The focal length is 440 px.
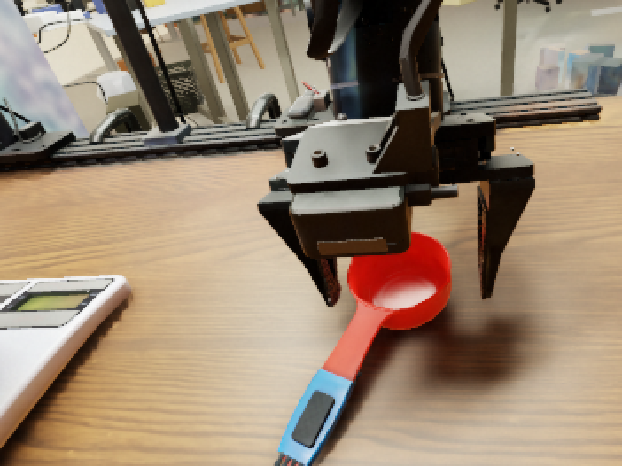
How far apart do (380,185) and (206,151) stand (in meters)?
0.447

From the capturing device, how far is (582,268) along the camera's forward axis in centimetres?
26.5

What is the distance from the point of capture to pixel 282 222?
230 millimetres

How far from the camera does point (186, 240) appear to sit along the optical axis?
0.411 m

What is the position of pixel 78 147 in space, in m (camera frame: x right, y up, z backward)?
(-0.292, 0.108, -0.634)

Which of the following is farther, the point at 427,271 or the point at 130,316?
the point at 130,316

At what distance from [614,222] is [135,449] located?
13.49 inches

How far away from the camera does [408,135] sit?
13.7 centimetres

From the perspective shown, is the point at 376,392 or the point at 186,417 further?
the point at 186,417

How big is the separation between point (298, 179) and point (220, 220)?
27.9cm

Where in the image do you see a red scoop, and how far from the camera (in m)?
(401, 302), 0.278 m

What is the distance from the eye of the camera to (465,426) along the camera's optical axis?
0.664 ft

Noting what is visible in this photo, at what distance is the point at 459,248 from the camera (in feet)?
1.023

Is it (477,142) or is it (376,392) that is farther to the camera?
(376,392)

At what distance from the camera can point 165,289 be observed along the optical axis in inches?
14.03

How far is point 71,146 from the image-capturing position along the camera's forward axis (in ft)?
2.130

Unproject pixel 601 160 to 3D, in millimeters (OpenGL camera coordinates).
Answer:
(266, 67, -365)

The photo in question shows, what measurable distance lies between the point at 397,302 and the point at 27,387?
0.218 m
